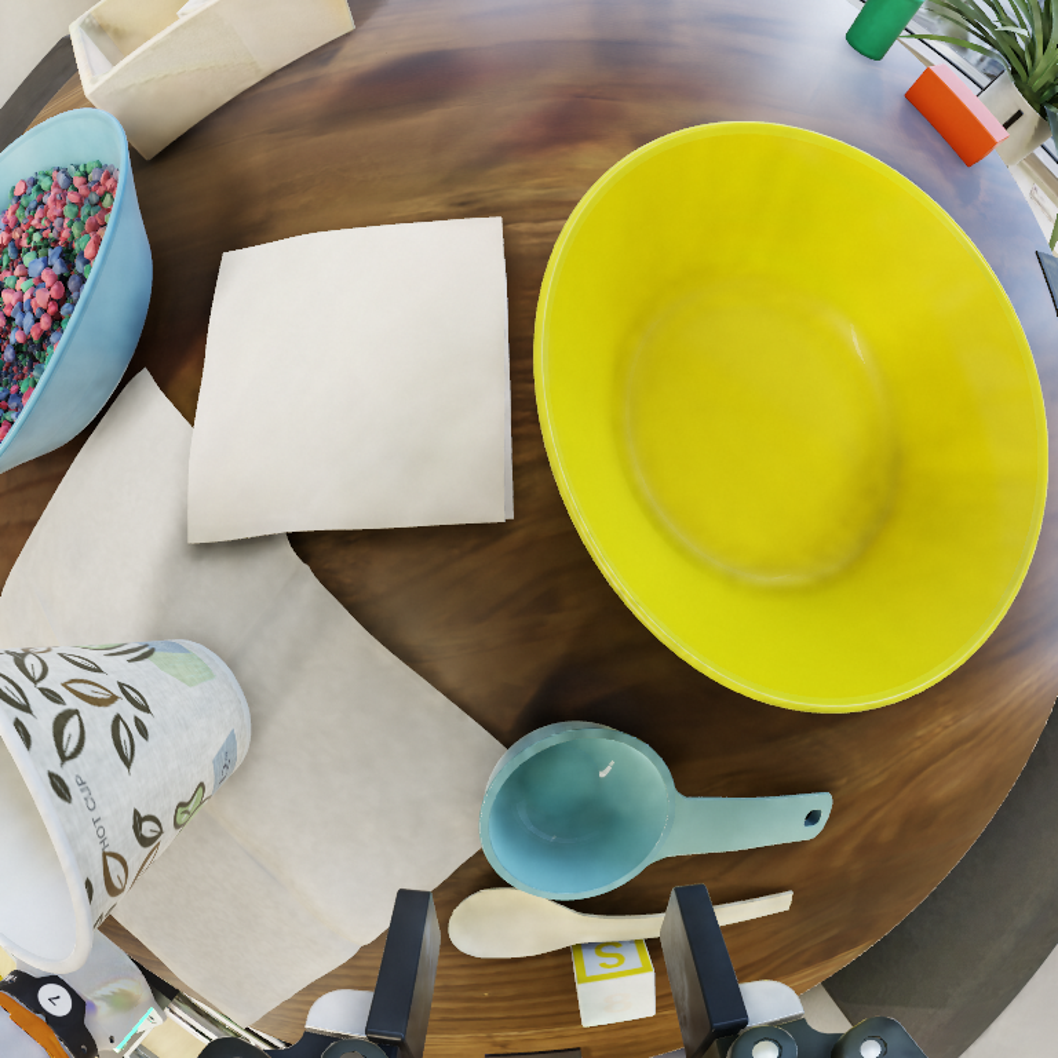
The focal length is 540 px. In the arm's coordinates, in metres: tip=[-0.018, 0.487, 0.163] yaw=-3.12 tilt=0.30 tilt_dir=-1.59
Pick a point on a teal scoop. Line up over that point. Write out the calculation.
Teal scoop: at (586, 780)
Going straight down, the gripper lands at: (541, 779)
Gap right in the picture ≈ 0.017 m
Gap up in the picture ≈ -0.002 m
Picture right, in the arm's axes = (cos(yaw), sin(yaw)) = (cos(-3.12), sin(-3.12)) = (-1.000, -0.022)
Picture up, in the arm's axes = (-sin(yaw), cos(yaw)) = (0.022, -1.000)
Move = gap right * picture right + gap up * picture up = 0.017 * (-1.000, -0.022) + (-0.002) * (0.022, -1.000) = (-0.017, 0.002) m
Target = tip + move = (-0.018, 0.487) + (-0.017, 0.002) = (-0.035, 0.489) m
Length of the move = sqrt((-0.017)^2 + 0.002^2) = 0.017 m
Lined up before moving (within 0.02 m)? 0.017 < 0.02, so yes
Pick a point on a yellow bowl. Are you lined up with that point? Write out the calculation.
Yellow bowl: at (852, 418)
Going straight down, the gripper lands at: (541, 779)
Gap right in the picture ≈ 0.123 m
Gap up in the picture ≈ 0.132 m
Picture right, in the arm's axes = (cos(yaw), sin(yaw)) = (cos(-3.12), sin(-3.12)) = (-1.000, -0.022)
Picture up, in the arm's axes = (-sin(yaw), cos(yaw)) = (0.022, -1.000)
Move = gap right * picture right + gap up * picture up = 0.123 * (-1.000, -0.022) + 0.132 * (0.022, -1.000) = (-0.120, -0.135) m
Target = tip + move = (-0.018, 0.487) + (-0.120, -0.135) = (-0.138, 0.352) m
Length of the move = sqrt((-0.120)^2 + (-0.135)^2) = 0.181 m
Lined up (within 0.02 m)? 0.181 >= 0.02, so no
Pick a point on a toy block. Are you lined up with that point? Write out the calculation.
Toy block: at (620, 996)
Going straight down, the gripper lands at: (541, 779)
Gap right in the picture ≈ 0.031 m
Gap up in the picture ≈ -0.091 m
Picture right, in the arm's axes = (cos(yaw), sin(yaw)) = (cos(-3.12), sin(-3.12)) = (-1.000, -0.022)
Picture up, in the arm's axes = (-sin(yaw), cos(yaw)) = (0.022, -1.000)
Move = gap right * picture right + gap up * picture up = 0.031 * (-1.000, -0.022) + (-0.091) * (0.022, -1.000) = (-0.033, 0.090) m
Target = tip + move = (-0.018, 0.487) + (-0.033, 0.090) = (-0.051, 0.577) m
Length of the move = sqrt((-0.033)^2 + 0.090^2) = 0.096 m
Lined up (within 0.02 m)? 0.096 >= 0.02, so no
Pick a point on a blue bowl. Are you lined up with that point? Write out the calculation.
Blue bowl: at (68, 402)
Going straight down, the gripper lands at: (541, 779)
Gap right in the picture ≈ -0.172 m
Gap up in the picture ≈ 0.132 m
Picture right, in the arm's axes = (cos(yaw), sin(yaw)) = (cos(-3.12), sin(-3.12)) = (-1.000, -0.022)
Picture up, in the arm's axes = (-sin(yaw), cos(yaw)) = (0.022, -1.000)
Move = gap right * picture right + gap up * picture up = -0.172 * (-1.000, -0.022) + 0.132 * (0.022, -1.000) = (0.175, -0.128) m
Target = tip + move = (-0.018, 0.487) + (0.175, -0.128) = (0.157, 0.359) m
Length of the move = sqrt(0.175^2 + (-0.128)^2) = 0.217 m
Lined up (within 0.02 m)? 0.217 >= 0.02, so no
